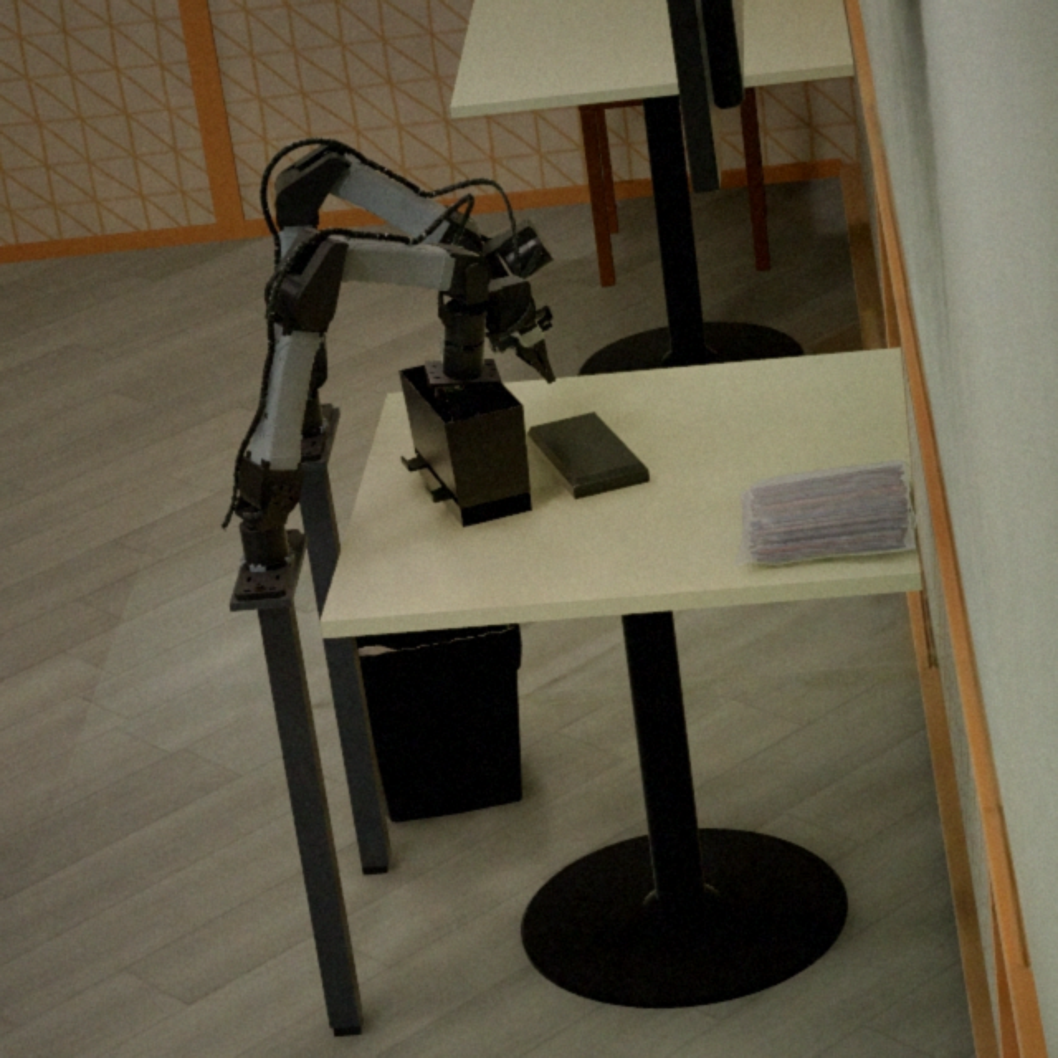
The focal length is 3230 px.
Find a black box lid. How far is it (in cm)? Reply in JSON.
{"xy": [564, 445], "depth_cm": 467.0}
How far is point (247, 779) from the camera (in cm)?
550.0
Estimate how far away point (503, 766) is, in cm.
527.5
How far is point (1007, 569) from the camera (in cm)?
304.9
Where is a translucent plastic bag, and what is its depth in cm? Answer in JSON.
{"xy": [860, 526], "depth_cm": 426.8}
